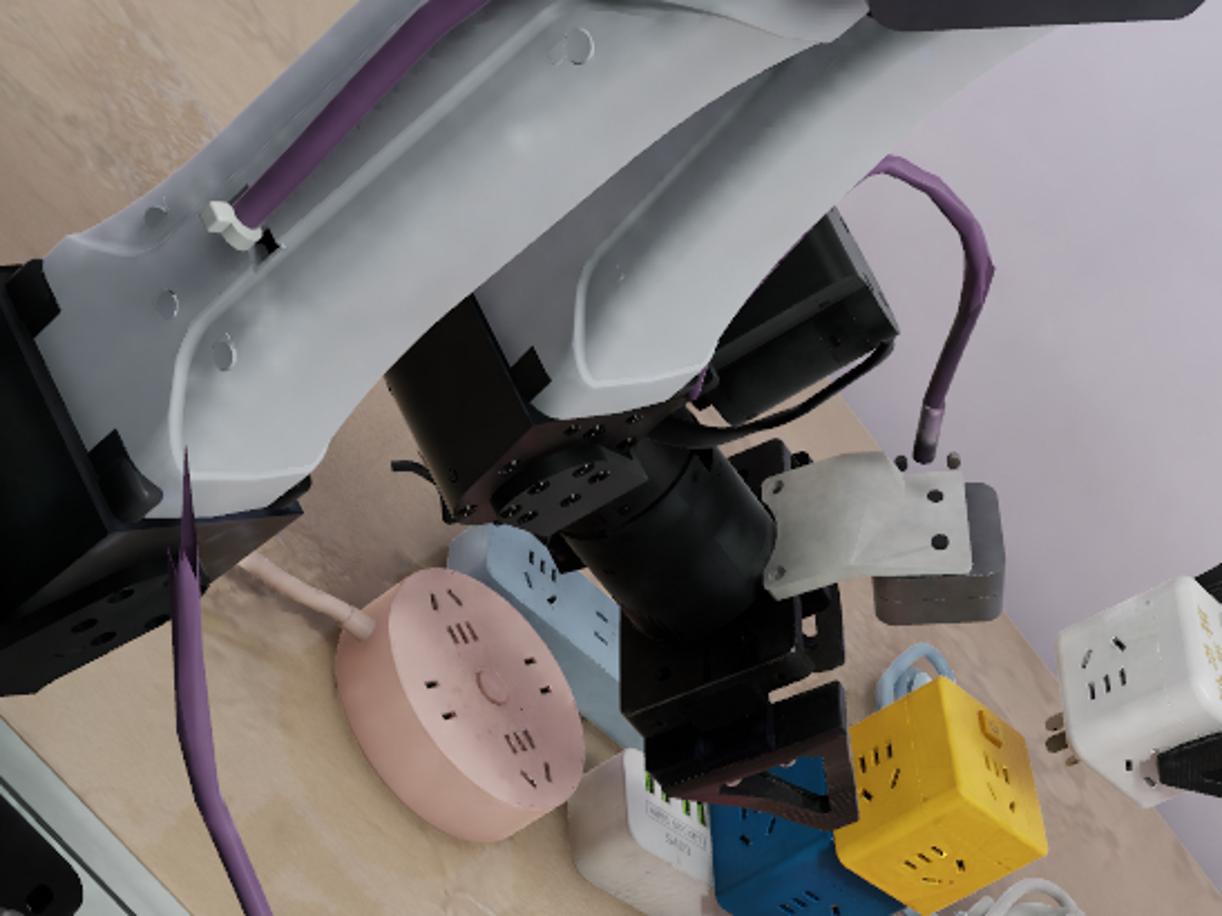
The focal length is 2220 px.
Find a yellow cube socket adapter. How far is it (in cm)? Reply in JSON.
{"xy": [955, 774], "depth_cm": 81.6}
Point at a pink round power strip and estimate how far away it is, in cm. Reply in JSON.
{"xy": [418, 660], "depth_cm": 79.0}
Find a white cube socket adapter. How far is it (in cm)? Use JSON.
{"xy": [1149, 682], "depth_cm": 77.8}
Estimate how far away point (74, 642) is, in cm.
52.4
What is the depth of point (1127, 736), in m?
0.78
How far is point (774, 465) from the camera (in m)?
0.76
